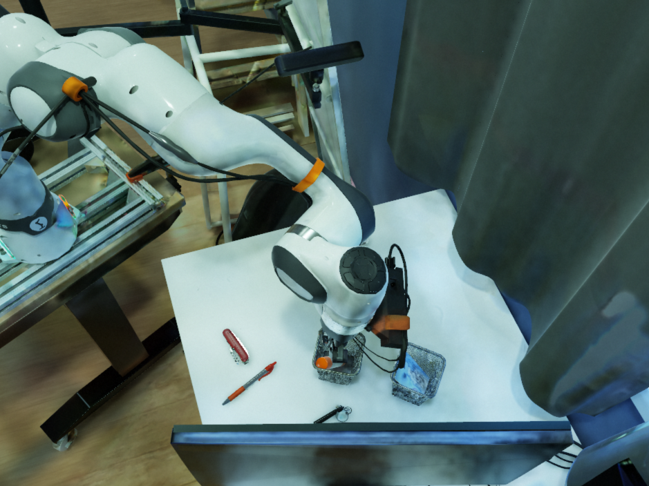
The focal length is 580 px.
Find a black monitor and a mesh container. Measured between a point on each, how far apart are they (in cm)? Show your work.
Black monitor: pixel (468, 453), depth ~ 85.9 cm
Mesh container: pixel (403, 395), depth ~ 127.1 cm
Offset across the image ~ 7.7 cm
Depth offset = 127.1 - 85.9 = 41.2 cm
Straight-line distance = sqrt(offset across the image**2 + depth offset**2) = sqrt(7.7**2 + 41.2**2) = 41.9 cm
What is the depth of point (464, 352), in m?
1.34
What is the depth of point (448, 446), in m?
0.81
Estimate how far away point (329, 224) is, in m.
0.85
